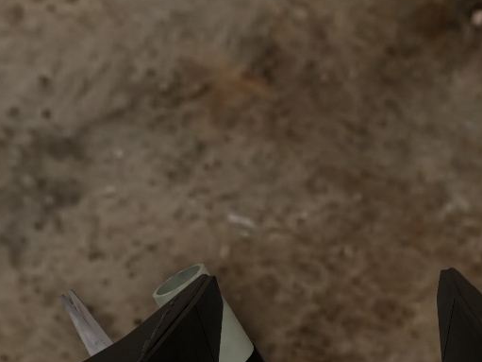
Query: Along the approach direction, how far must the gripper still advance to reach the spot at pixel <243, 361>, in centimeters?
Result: 2.6 cm.
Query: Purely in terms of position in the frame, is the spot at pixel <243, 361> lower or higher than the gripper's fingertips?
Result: Lower.
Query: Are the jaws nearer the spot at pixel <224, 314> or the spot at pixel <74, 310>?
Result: The spot at pixel <224, 314>.
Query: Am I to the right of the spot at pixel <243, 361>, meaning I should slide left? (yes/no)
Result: Yes.
